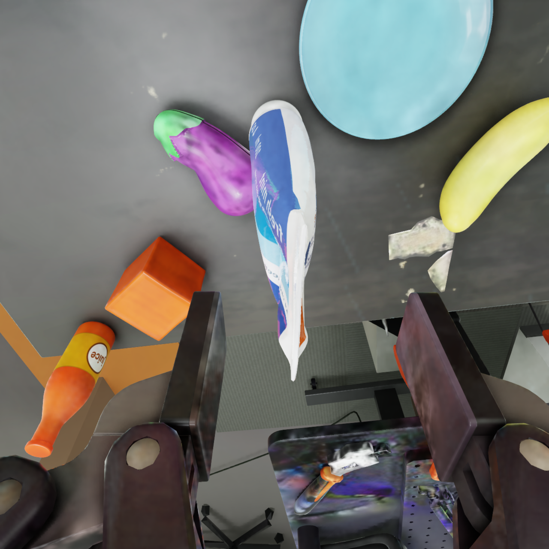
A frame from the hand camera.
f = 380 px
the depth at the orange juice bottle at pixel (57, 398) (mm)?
The orange juice bottle at pixel (57, 398) sits about 275 mm away.
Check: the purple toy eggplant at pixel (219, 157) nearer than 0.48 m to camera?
yes
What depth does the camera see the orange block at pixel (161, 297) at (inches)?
10.3 in.
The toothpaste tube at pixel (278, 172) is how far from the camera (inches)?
The toothpaste tube at pixel (278, 172) sits about 4.9 in away.
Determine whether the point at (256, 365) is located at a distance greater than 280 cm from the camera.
no
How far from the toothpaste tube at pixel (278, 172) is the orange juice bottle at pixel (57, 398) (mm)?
Best guess: 250 mm.
